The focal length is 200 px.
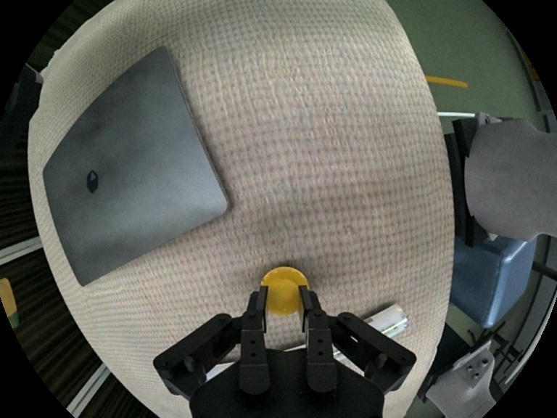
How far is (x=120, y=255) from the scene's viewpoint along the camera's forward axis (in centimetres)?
17.9

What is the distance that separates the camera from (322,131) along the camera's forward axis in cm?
17.6

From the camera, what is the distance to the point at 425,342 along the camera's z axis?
217 mm

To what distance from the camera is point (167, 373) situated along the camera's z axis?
61 mm

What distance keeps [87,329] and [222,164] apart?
0.448m

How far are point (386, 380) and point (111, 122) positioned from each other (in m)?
0.313

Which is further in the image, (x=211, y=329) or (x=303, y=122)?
(x=303, y=122)

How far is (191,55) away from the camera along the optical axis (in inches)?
6.36

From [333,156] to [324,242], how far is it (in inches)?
3.28

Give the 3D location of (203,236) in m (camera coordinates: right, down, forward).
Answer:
(-0.075, 0.028, 0.191)

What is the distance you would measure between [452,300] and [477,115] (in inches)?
16.99

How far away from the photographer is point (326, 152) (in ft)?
0.587

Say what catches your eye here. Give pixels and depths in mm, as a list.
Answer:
- grey laptop (143, 197): 167 mm
- small yellow toy (282, 306): 143 mm

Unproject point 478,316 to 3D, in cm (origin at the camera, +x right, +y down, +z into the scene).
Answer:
(42.9, 23.0, 23.2)

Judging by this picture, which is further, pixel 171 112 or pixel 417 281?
pixel 417 281

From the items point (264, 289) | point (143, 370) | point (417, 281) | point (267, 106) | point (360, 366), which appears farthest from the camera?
point (143, 370)

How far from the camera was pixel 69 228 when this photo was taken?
0.567 feet

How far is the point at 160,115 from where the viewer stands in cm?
15.8
